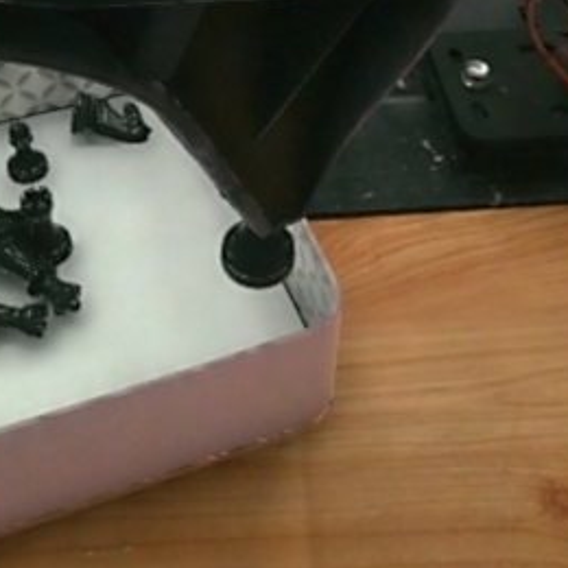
Question: distance camera the surface at 123,516
Tell me briefly.
Answer: The camera is 26.0 cm from the surface at 123,516.

Question: How far does the surface at 462,564 lie from the point of view of this shot? Tell me briefly.
Answer: The depth is 25.5 cm.

Question: Checking: how far is the surface at 440,459 from my camera right now? Tell me briefly.
Answer: 27.4 cm, roughly.

